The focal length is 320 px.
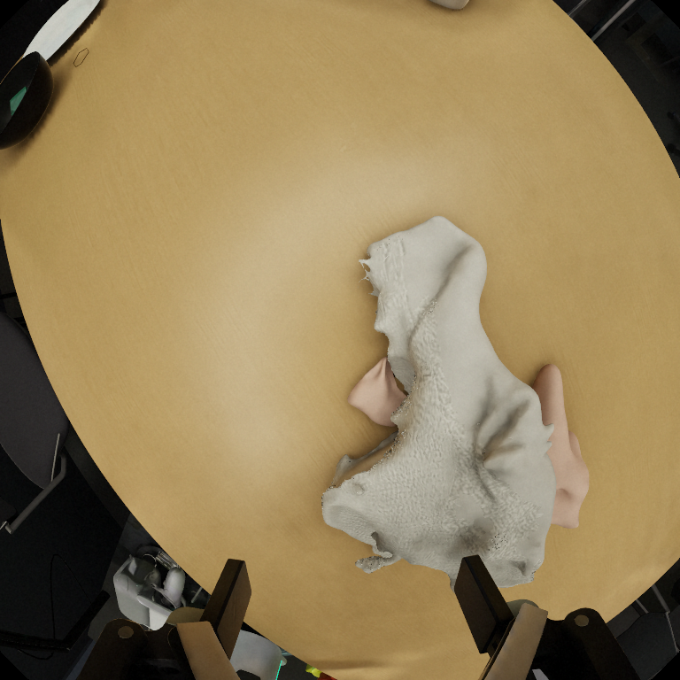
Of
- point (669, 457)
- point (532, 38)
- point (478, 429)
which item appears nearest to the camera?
point (478, 429)

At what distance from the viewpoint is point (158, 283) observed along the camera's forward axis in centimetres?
27.2

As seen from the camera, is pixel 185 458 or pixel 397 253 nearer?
pixel 397 253

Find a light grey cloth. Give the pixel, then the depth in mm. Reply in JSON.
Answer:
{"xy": [461, 440], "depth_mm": 191}

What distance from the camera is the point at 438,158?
0.817ft

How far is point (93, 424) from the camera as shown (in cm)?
29.7

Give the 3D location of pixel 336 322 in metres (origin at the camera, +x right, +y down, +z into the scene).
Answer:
(-0.003, -0.015, 0.272)

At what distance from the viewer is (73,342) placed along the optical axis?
28.4 cm

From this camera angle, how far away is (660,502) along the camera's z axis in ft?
0.957

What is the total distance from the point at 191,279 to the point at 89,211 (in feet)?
0.573

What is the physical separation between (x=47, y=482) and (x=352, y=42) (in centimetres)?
123.4

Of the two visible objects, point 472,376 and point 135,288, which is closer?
point 472,376

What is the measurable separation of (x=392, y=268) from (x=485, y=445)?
0.144m

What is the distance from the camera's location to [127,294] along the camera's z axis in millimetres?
275

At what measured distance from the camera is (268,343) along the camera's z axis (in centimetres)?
27.6

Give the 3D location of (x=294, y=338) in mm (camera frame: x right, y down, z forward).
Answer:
(-40, -1, 275)

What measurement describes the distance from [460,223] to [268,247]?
172mm

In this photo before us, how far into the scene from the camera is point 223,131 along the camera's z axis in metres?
0.251
